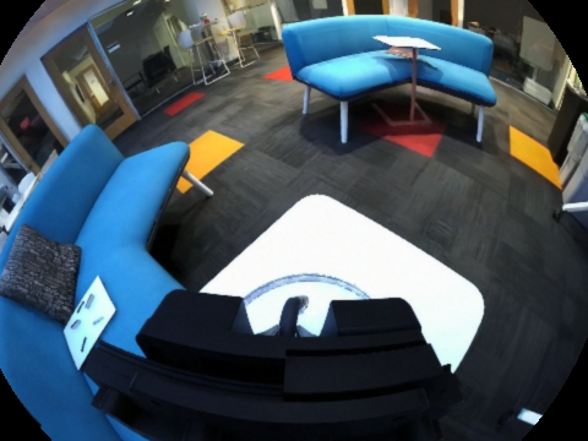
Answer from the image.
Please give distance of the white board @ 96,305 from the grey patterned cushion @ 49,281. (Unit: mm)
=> Approximately 259 millimetres
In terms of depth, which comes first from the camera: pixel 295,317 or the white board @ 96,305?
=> Pixel 295,317
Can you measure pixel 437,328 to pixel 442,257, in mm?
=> Approximately 817 millimetres
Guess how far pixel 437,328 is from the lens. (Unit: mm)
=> Approximately 228 millimetres
